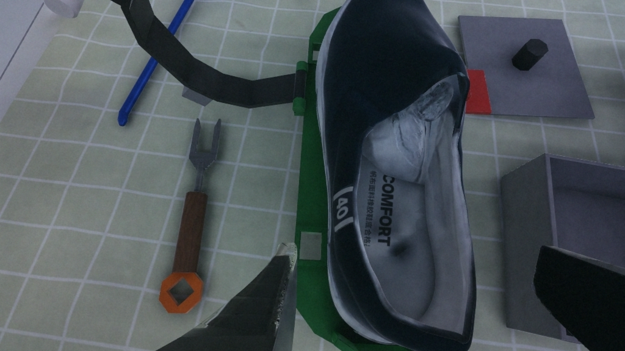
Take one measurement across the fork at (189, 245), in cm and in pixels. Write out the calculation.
Actual size ≈ 12.8 cm
Edge pixels: (177, 313), (206, 152)
Size in pixels = √((206 - 177)² + (313 - 152)²) = 164 px
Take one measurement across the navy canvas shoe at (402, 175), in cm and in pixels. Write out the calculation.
Actual size ≈ 7.3 cm
Edge pixels: (326, 178), (462, 173)
Size in pixels = √((462 - 326)² + (178 - 173)²) = 136 px
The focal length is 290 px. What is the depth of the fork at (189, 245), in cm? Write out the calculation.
Depth = focal length × actual size / size in pixels = 290 × 12.8 / 164 = 22.6 cm
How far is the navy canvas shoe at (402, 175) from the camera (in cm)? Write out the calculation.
Depth = focal length × actual size / size in pixels = 290 × 7.3 / 136 = 15.6 cm
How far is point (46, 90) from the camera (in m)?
0.290
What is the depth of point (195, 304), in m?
0.214
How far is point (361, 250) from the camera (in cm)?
12.8
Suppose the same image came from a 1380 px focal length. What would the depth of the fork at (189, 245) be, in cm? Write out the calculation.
Depth = focal length × actual size / size in pixels = 1380 × 12.8 / 164 = 107.7 cm
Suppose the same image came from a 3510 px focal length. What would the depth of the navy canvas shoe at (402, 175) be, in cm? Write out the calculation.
Depth = focal length × actual size / size in pixels = 3510 × 7.3 / 136 = 188.4 cm
